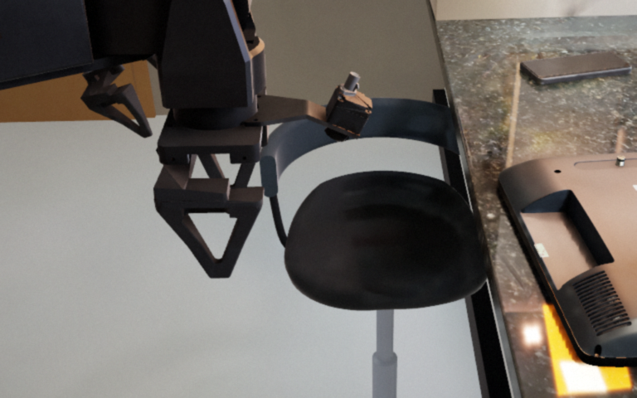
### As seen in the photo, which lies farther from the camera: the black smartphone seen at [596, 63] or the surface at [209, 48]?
black smartphone seen at [596, 63]

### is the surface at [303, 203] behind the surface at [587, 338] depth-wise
Yes

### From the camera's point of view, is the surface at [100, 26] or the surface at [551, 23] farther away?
surface at [551, 23]

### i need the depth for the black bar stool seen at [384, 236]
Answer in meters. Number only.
1.48

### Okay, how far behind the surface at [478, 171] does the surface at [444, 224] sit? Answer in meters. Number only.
0.49

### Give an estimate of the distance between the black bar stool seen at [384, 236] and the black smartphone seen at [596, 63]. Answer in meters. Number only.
0.49

